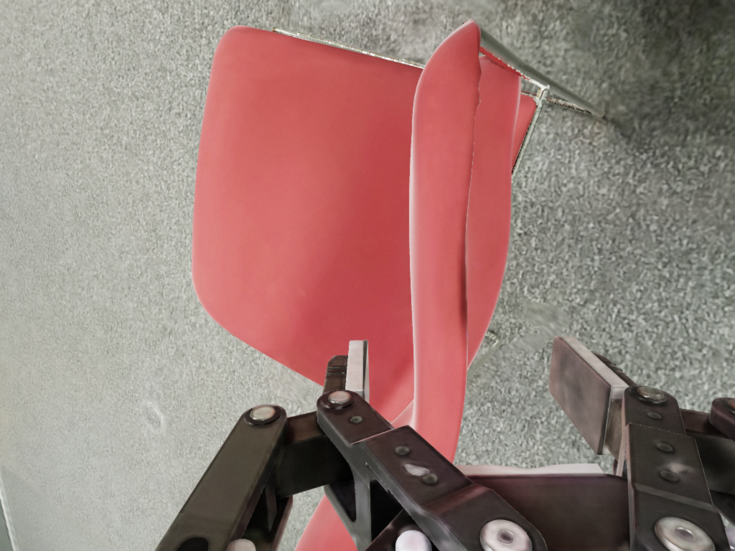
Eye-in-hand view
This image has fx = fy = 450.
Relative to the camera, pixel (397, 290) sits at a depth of 577 mm.
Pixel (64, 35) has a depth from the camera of 1439 mm.
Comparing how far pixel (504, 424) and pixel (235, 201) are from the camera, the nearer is pixel (235, 201).
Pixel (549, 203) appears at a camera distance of 860 mm.
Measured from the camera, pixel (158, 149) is 1358 mm away.
